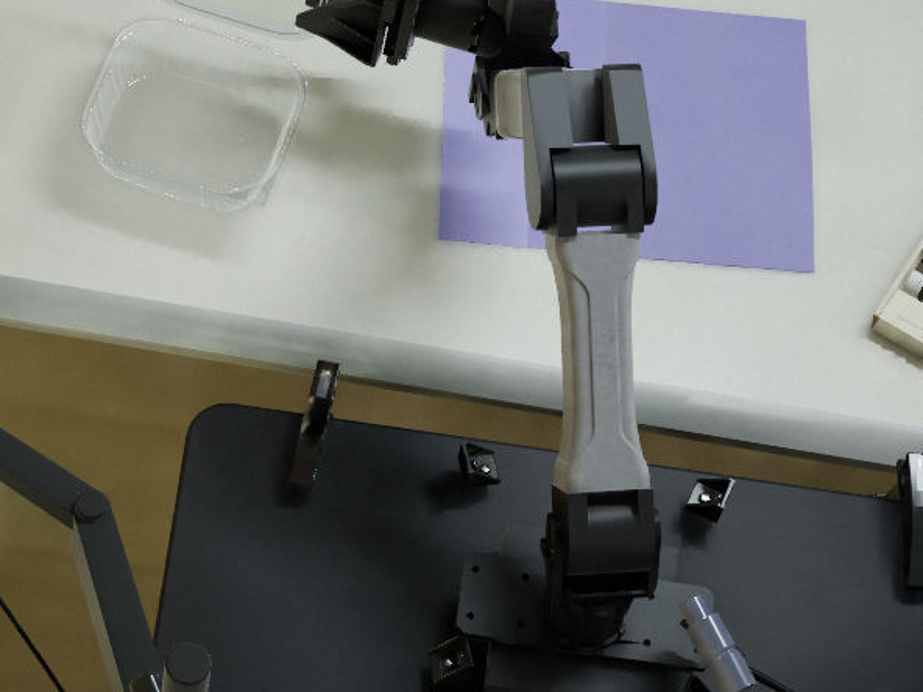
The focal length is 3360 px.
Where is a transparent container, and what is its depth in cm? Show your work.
Pixel: (159, 103)
Endpoints: (90, 79), (294, 147)
Size in the image = √((294 - 90)² + (147 - 79)²) = 215 px
Actual size ≈ 18.4 cm
Distance = focal length × actual size / size in the image = 3360 × 18.4 / 215 = 287.6 cm
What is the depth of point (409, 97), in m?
2.96
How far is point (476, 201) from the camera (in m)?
2.91
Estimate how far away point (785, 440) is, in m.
2.83
